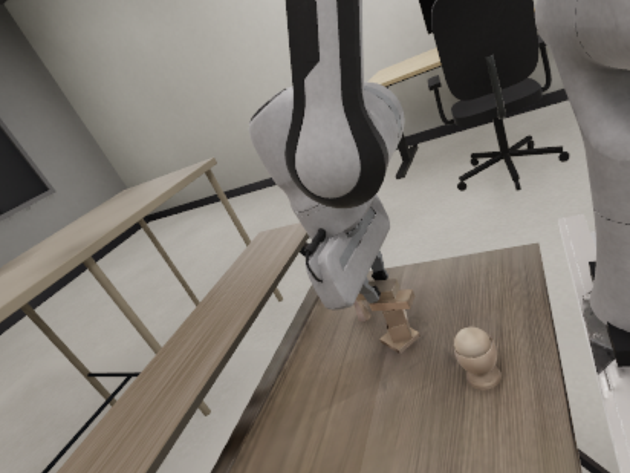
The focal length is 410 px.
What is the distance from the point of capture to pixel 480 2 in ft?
6.44

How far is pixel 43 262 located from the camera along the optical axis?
151.8cm

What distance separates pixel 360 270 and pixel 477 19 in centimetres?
197.8

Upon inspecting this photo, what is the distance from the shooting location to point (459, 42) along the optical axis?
6.816ft

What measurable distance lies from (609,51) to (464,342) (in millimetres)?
317

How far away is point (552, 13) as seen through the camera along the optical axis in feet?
1.28

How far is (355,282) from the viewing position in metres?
0.52

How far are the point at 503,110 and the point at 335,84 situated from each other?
7.022ft

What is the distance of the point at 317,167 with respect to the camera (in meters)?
0.38

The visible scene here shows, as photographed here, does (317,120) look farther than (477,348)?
No

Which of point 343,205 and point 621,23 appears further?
point 343,205

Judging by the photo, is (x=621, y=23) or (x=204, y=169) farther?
(x=204, y=169)

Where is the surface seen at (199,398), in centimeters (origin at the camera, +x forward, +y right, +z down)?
(50.8, -14.4, 20.3)

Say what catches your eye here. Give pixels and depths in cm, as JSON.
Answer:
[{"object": "wooden egg cup", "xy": [479, 371], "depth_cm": 47.8}]

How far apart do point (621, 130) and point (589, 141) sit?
0.097 ft

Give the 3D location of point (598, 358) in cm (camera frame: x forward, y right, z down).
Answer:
(46.9, 33.4, 14.4)

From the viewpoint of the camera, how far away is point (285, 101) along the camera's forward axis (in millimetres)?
469

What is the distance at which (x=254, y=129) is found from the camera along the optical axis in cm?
48.3
